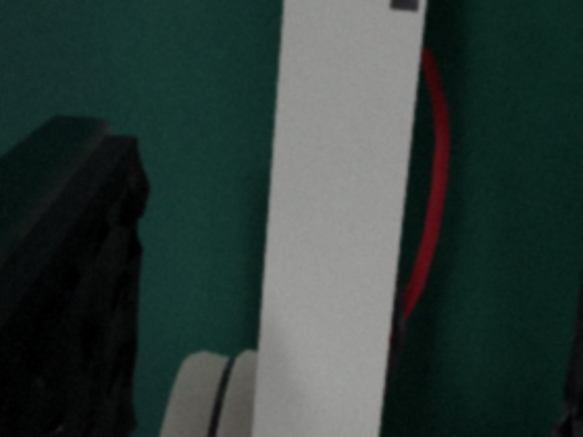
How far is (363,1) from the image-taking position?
0.097 metres

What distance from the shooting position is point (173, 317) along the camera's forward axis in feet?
0.529

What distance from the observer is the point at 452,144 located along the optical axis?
0.128 m

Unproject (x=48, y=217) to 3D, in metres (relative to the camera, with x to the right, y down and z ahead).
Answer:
(-0.013, 0.000, 0.072)

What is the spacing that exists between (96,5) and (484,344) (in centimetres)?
5.8

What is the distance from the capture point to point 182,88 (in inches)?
5.84

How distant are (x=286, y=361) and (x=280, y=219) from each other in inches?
0.45

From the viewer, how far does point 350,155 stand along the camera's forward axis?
100 mm

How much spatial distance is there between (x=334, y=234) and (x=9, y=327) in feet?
0.154

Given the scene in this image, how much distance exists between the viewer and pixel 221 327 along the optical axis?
6.16 inches

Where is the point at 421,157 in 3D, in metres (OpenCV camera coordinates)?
(0.012, -0.006, 0.131)

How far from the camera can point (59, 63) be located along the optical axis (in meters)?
0.160

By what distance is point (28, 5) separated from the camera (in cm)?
16.0

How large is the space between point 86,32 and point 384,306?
0.066 meters

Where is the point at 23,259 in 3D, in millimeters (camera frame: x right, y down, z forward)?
(-13, 2, 65)

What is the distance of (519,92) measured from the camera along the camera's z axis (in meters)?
0.121
